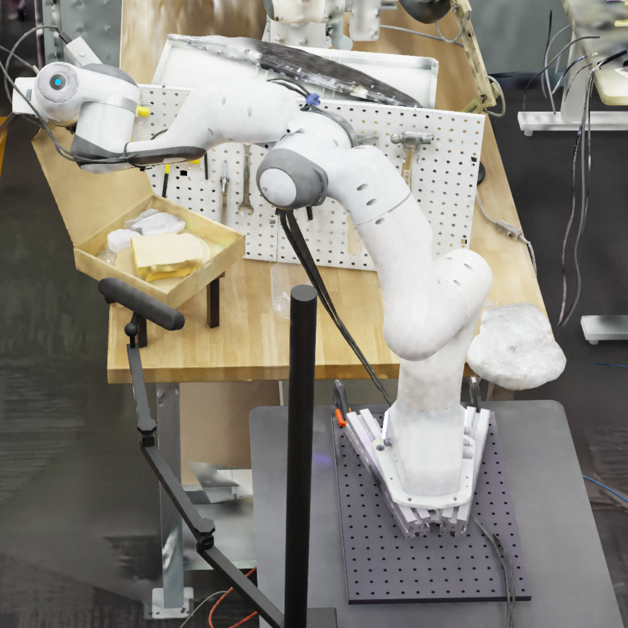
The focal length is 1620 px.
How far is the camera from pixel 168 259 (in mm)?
3177

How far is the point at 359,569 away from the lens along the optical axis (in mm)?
2765

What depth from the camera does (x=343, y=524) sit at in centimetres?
284.5

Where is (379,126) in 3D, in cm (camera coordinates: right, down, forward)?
(13.3, -37.7, 326.7)

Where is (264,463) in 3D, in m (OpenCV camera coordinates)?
(-0.090, 0.275, 2.974)

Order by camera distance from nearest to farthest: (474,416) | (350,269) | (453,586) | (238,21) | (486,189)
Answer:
(453,586) → (474,416) → (350,269) → (486,189) → (238,21)

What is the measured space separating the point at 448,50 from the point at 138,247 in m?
1.375

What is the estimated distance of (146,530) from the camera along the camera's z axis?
12.733 feet

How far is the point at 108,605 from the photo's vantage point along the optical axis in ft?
12.122

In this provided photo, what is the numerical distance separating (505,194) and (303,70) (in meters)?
0.657

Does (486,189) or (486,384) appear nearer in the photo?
(486,189)

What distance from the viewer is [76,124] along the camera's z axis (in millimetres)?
2995

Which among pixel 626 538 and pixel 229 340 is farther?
pixel 626 538

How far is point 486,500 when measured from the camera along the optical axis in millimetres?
2901

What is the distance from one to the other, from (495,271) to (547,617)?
3.260 feet

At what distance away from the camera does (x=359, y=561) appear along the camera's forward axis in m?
2.779

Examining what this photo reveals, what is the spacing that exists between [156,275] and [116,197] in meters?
0.195
